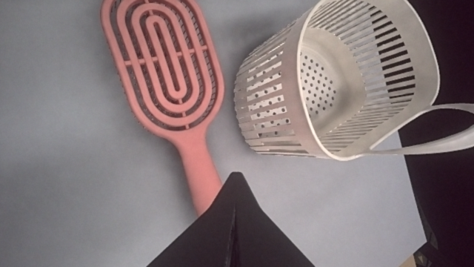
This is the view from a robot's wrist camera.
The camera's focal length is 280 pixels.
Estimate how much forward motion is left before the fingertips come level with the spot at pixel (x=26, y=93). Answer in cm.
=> The approach depth from the fingertips to the spot at pixel (x=26, y=93) is about 8.6 cm.
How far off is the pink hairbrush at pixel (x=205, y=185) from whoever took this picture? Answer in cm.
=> Judging by eye, the pink hairbrush is 21.6 cm from the camera.
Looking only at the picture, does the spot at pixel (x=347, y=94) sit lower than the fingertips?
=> No.
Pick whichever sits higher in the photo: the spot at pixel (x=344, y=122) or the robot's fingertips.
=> The spot at pixel (x=344, y=122) is higher in the photo.
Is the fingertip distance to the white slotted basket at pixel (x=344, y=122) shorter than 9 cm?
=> no
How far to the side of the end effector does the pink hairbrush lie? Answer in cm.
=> Seen from the wrist camera, the pink hairbrush is offset from the fingertips by 2.5 cm left.
